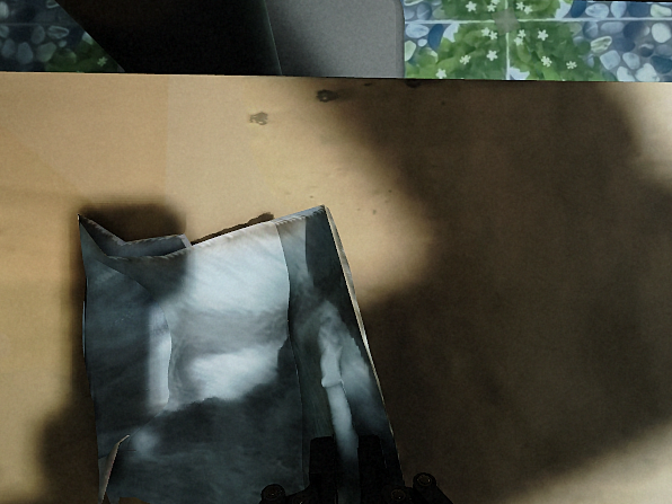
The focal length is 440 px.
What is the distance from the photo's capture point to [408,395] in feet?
0.839

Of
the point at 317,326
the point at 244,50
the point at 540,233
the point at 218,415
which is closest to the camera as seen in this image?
the point at 317,326

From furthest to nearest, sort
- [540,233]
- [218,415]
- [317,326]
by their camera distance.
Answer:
1. [540,233]
2. [218,415]
3. [317,326]

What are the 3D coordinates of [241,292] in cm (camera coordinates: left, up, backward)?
(5.0, -2.2, -23.2)

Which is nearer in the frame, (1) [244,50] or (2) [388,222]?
(2) [388,222]

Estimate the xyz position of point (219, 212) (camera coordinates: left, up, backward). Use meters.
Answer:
(0.069, 0.023, -0.259)

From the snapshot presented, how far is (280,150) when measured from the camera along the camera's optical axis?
0.860 feet

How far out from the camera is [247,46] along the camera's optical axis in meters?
0.329

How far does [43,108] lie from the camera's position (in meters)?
0.261

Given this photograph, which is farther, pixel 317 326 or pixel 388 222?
pixel 388 222

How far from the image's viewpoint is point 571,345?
0.259 metres

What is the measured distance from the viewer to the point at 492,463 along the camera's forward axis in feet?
0.835

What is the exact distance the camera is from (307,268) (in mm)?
210

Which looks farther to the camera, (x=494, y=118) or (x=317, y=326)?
(x=494, y=118)

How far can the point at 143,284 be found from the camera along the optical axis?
0.243m

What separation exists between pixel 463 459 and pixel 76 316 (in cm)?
24.0

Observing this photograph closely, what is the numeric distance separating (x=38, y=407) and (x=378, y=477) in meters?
0.215

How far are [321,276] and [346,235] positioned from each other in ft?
0.213

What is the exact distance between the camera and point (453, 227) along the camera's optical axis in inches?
10.29

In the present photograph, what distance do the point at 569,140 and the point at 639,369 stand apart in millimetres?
141

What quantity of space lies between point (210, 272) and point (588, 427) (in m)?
0.233

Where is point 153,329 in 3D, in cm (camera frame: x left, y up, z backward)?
(10.1, -4.3, -24.3)

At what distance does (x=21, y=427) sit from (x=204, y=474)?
0.111 metres
